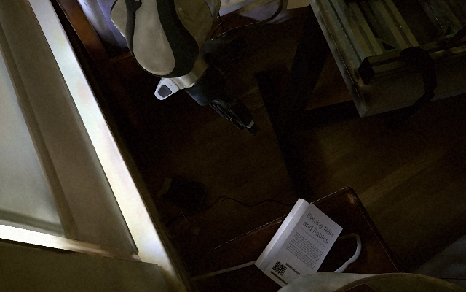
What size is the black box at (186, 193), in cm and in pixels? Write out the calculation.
Physical size ≈ 18.1 cm
Edges: (163, 185), (203, 199)
Size in the image = √((203 - 163)² + (199 - 185)²) = 42 px
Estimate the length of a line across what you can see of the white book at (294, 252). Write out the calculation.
Physical size ≈ 19.4 cm
Edges: (275, 281), (323, 212)
Size in the image = √((323 - 275)² + (281 - 212)²) = 84 px
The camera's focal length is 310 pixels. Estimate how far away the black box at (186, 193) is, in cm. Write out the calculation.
Depth = focal length × physical size / size in the image = 310 × 18.1 / 42 = 133.6 cm
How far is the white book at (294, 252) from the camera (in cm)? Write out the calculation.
Depth = focal length × physical size / size in the image = 310 × 19.4 / 84 = 71.6 cm
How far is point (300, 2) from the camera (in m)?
1.118
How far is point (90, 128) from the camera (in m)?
0.694
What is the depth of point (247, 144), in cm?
143.1
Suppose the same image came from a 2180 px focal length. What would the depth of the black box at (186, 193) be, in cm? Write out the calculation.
Depth = focal length × physical size / size in the image = 2180 × 18.1 / 42 = 939.5 cm
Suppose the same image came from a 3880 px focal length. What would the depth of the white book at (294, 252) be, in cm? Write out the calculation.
Depth = focal length × physical size / size in the image = 3880 × 19.4 / 84 = 896.1 cm
